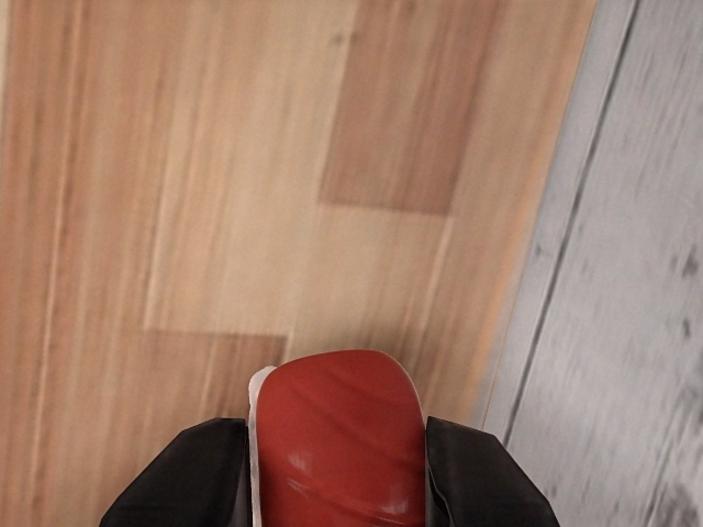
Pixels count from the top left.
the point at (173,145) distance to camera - 19 cm
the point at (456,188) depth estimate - 21 cm
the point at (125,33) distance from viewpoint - 18 cm
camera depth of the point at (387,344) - 22 cm
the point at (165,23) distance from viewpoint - 18 cm
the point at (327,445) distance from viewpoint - 16 cm
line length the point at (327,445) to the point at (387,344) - 6 cm
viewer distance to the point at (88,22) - 18 cm
